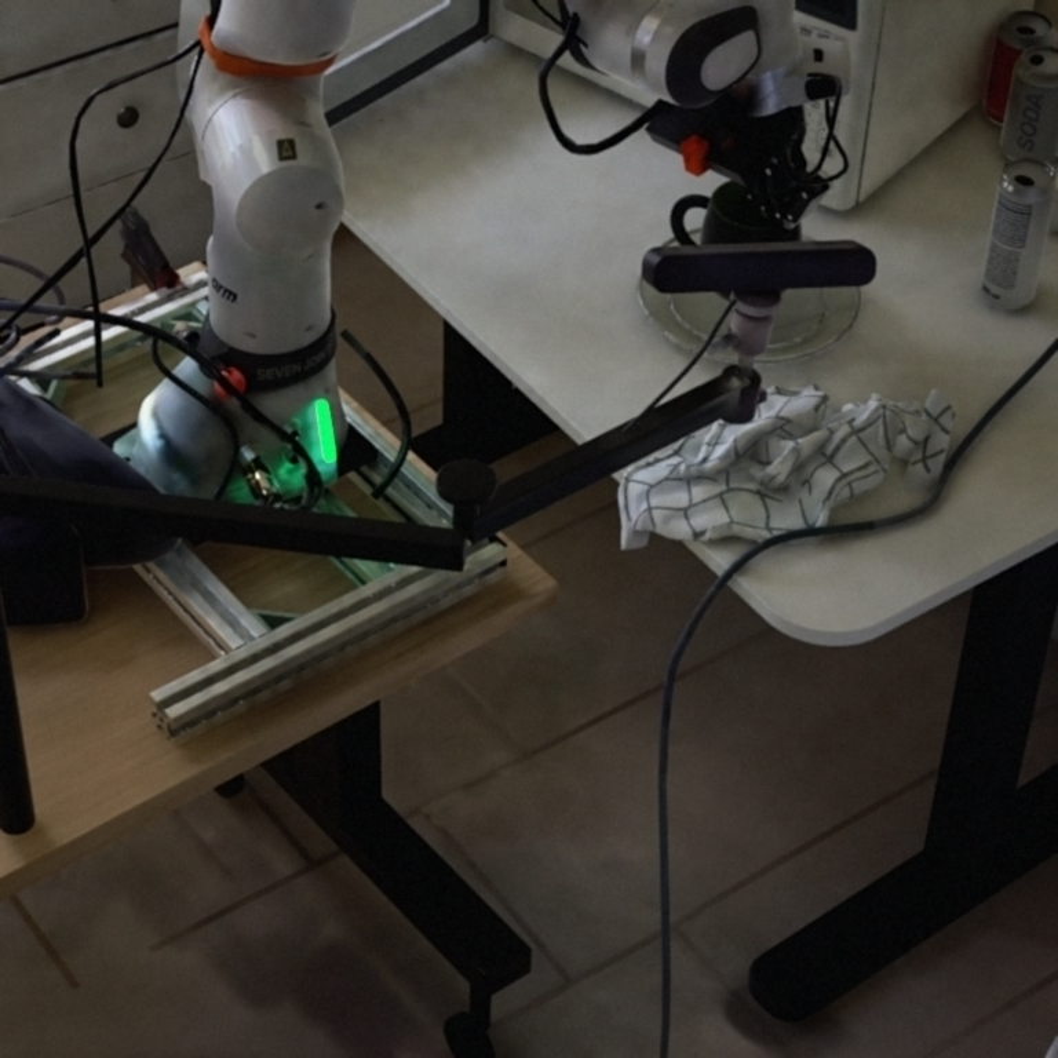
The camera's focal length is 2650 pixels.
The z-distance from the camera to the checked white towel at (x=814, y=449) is 2.52 m.
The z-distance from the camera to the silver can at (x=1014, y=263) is 2.72 m.
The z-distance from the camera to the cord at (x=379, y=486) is 2.40 m.
